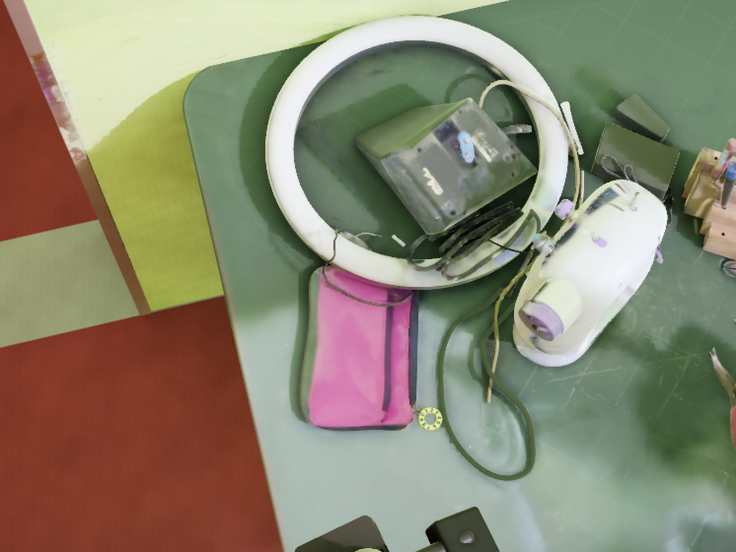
**For the log: distance between the spot at pixel column 277, row 325 and the red handled pliers near column 725, row 378?
[A] 0.60 m
[B] 0.42 m
[C] 0.85 m**
[B]

**does the camera sit more than 0.7 m from the white ring light near column 460, row 42
[A] Yes
[B] No**
[A]

**the camera and the pink zip pouch near column 378, row 345 more than 2.3 m apart?
[A] No
[B] Yes**
[A]

